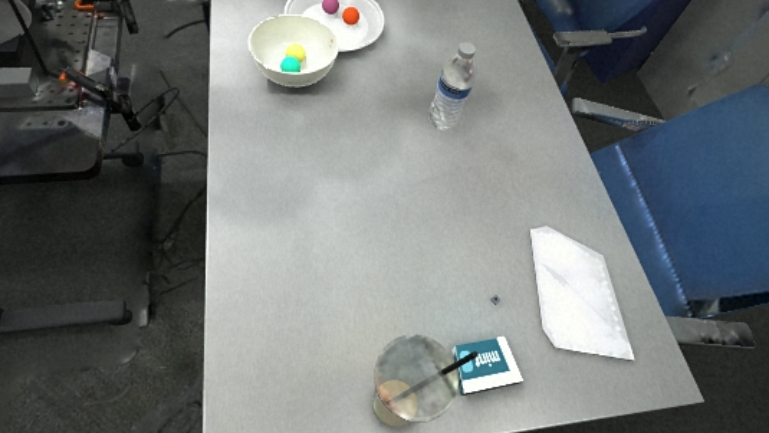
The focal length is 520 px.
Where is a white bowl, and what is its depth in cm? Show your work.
Position in the image: (308, 30)
Opposite edges: (250, 50), (338, 50)
Size in the image = 338 − 250 = 88 px
Physical size ≈ 17.5 cm
Distance from the camera = focal length × physical size ÷ size in the image = 520 × 17.5 ÷ 88 = 103.4 cm
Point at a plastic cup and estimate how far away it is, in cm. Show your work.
Position in the image: (410, 367)
Opposite edges: (406, 425), (433, 339)
Size in the image = √((433 − 406)² + (425 − 339)²) = 90 px
Physical size ≈ 10.9 cm
Distance from the camera = focal length × physical size ÷ size in the image = 520 × 10.9 ÷ 90 = 63.0 cm
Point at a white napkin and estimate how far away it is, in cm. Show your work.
Position in the image: (564, 262)
Opposite edges: (554, 230), (591, 353)
Size in the image = √((591 − 554)² + (353 − 230)²) = 128 px
Physical size ≈ 22.1 cm
Distance from the camera = focal length × physical size ÷ size in the image = 520 × 22.1 ÷ 128 = 89.8 cm
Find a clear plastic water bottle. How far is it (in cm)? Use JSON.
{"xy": [459, 84], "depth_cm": 92.1}
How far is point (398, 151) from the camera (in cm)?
99.4
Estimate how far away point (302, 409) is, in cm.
72.1
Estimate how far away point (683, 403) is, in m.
0.798
